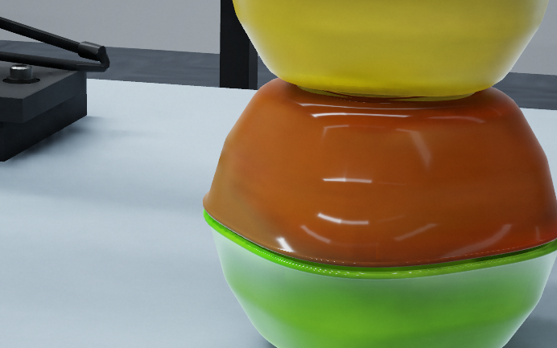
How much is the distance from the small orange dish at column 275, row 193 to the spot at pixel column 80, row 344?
The small orange dish at column 275, row 193 and the spot at pixel column 80, row 344 are 8.5 cm apart.
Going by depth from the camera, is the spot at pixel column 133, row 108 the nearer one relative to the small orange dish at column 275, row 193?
nope
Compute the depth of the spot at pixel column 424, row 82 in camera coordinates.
The estimated depth of the spot at pixel column 424, row 82 from the camera is 40.7 cm.
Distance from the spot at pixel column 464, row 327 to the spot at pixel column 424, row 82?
Straight-line distance, the spot at pixel column 424, row 82 to the spot at pixel column 464, row 327: 6.9 cm.
